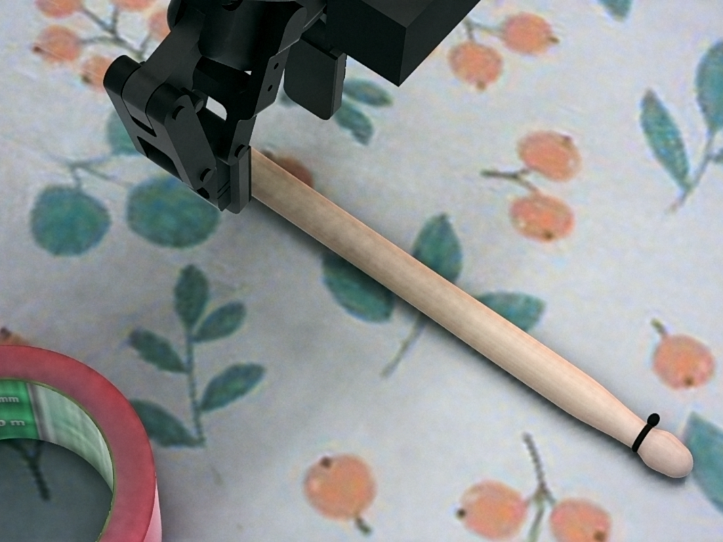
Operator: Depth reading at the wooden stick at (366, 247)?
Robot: About 62.8 cm.
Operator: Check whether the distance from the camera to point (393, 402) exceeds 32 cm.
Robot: yes
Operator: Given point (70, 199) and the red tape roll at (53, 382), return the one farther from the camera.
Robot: I'd go with point (70, 199).
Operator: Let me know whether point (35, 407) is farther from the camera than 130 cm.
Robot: no
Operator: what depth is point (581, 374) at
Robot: I'd say 60.7 cm.
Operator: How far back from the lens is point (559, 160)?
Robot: Point (559, 160) sits about 67.1 cm away.
